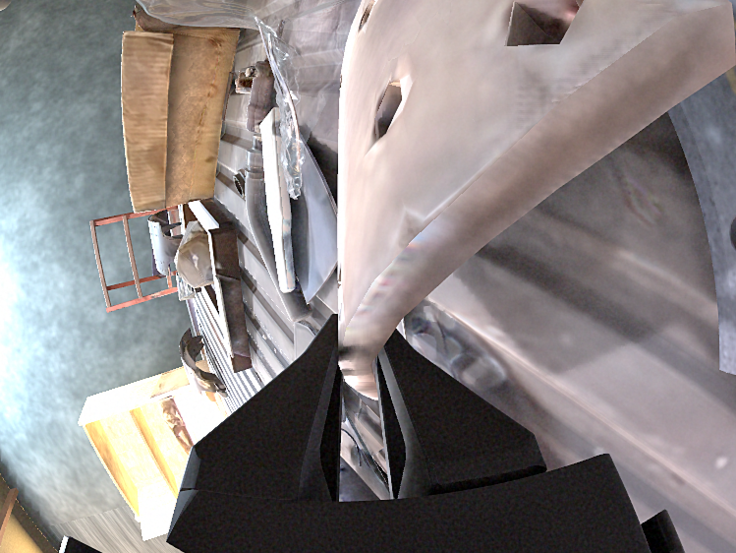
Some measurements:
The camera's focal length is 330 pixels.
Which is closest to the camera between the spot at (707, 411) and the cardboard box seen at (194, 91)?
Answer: The spot at (707, 411).
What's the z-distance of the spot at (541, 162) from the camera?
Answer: Approx. 3.2 centimeters.
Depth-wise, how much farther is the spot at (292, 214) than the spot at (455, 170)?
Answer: Approx. 30.8 centimeters.
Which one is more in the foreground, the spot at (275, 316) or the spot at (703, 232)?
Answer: The spot at (703, 232).
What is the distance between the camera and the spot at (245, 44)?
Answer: Approx. 36.7 centimeters.
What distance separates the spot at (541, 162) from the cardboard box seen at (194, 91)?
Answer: Approx. 56.1 centimeters.
